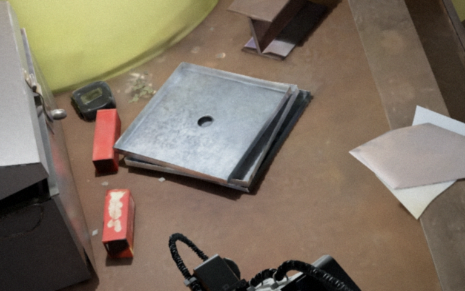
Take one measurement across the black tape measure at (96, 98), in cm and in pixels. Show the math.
Physical span: about 7.1 cm
Endpoints: (77, 109), (111, 90)
Span in the image = sqrt((111 - 77)^2 + (109 - 90)^2) = 39 px
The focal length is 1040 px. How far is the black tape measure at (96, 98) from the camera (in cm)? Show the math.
Distance = focal length * physical span / span in the image = 1040 * 7.1 / 39 = 189.3 cm
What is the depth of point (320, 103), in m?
1.819
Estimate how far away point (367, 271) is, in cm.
154.0
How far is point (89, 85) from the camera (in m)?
1.942
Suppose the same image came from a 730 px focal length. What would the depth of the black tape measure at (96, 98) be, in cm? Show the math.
Distance = focal length * physical span / span in the image = 730 * 7.1 / 39 = 132.9 cm
